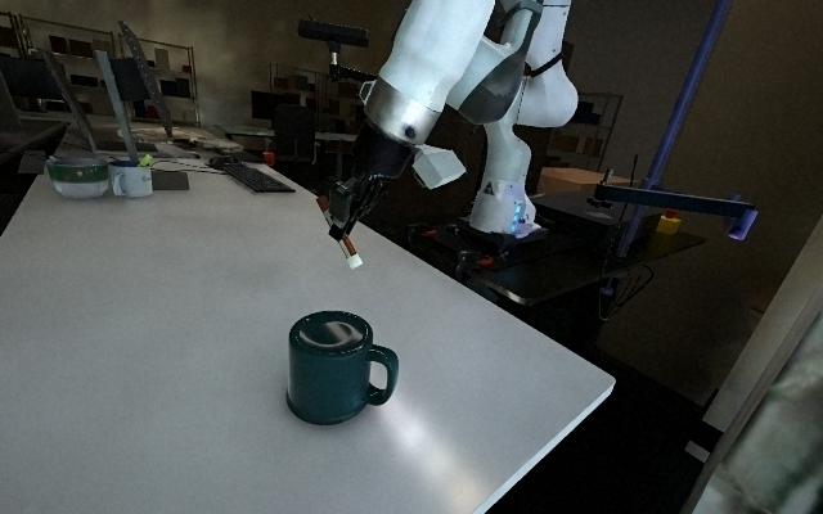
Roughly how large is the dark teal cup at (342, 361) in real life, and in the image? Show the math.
Physical size ≈ 13.1 cm
Edge pixels: (342, 310), (342, 422)
Apparent size = 422 − 310 = 112 px
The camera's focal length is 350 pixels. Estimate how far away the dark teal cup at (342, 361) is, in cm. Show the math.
Distance = focal length × physical size ÷ apparent size = 350 × 13.1 ÷ 112 = 40.9 cm
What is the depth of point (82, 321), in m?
0.516
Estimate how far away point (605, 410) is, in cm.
166.1
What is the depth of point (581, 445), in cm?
145.7
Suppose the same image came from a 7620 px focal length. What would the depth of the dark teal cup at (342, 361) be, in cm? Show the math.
Distance = focal length × physical size ÷ apparent size = 7620 × 13.1 ÷ 112 = 891.3 cm
